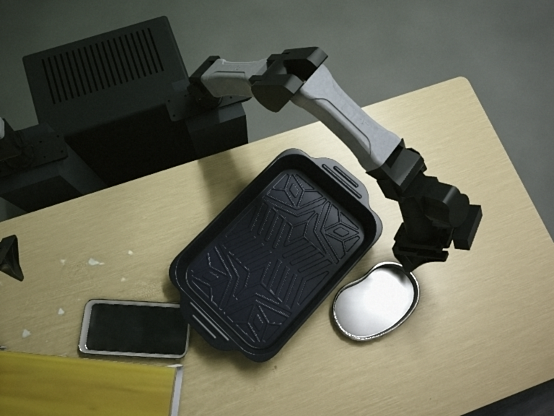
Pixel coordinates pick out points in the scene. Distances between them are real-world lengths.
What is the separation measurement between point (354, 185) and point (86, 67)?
77.5cm

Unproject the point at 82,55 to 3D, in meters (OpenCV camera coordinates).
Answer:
(-0.515, -0.402, 1.282)

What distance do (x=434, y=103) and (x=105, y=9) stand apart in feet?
5.160

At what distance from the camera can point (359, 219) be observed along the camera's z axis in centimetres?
107.3

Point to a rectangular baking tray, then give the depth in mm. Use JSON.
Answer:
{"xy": [146, 319], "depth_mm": 1006}

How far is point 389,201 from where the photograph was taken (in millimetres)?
1091

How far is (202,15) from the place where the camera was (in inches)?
82.26

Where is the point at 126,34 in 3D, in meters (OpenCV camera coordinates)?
(-0.405, -0.467, 1.303)

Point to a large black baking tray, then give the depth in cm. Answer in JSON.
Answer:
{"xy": [320, 223], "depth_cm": 107.2}

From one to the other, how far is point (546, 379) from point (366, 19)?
1622mm

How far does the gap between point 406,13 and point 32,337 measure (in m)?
1.908

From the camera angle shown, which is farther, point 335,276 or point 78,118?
point 78,118

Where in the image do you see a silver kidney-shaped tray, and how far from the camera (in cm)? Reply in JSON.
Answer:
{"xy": [372, 312], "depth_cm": 102.0}

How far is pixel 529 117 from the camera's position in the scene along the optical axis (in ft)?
6.511

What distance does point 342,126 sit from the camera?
77.2cm

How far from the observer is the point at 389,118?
114.9cm

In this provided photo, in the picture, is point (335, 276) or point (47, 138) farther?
point (47, 138)

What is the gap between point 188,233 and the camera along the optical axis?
41.74 inches

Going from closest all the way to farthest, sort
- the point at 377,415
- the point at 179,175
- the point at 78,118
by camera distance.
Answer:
the point at 377,415
the point at 179,175
the point at 78,118

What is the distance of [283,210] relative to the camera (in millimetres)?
1078
